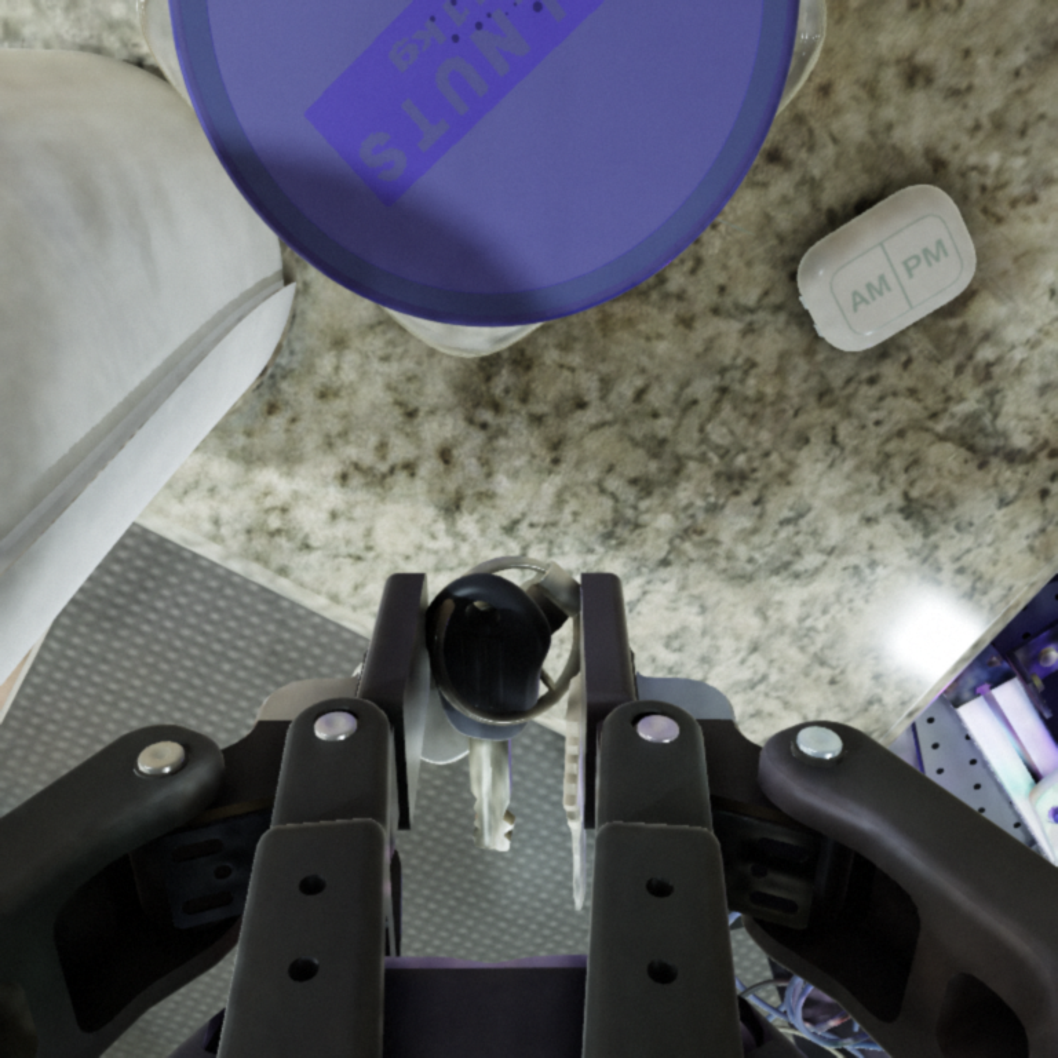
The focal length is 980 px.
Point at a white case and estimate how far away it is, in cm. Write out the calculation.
Location: (891, 284)
Edges: (856, 217), (917, 320)
Size in pixels = √((917 - 856)² + (320 - 217)²) = 120 px
Physical size ≈ 4.4 cm
Distance from the camera = focal length × physical size / size in pixels = 980 × 4.4 / 120 = 35.9 cm
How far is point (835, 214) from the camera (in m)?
0.361
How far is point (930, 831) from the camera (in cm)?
9.7
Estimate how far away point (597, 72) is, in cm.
18.0
